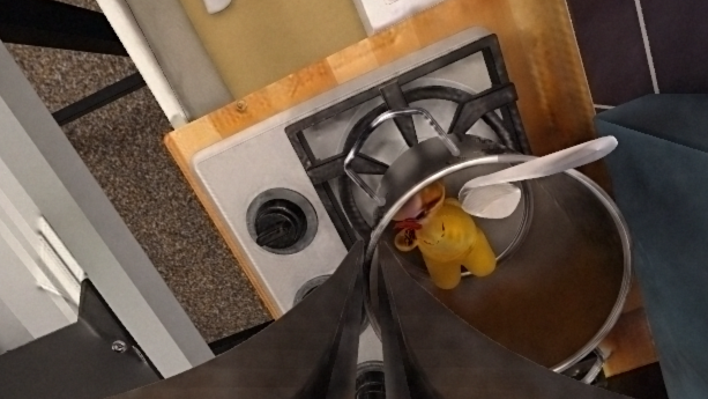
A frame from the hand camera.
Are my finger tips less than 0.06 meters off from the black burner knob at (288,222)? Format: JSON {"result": false}
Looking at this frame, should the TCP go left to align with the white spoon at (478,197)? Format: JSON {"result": false}
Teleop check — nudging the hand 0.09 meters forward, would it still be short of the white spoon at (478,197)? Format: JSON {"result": false}
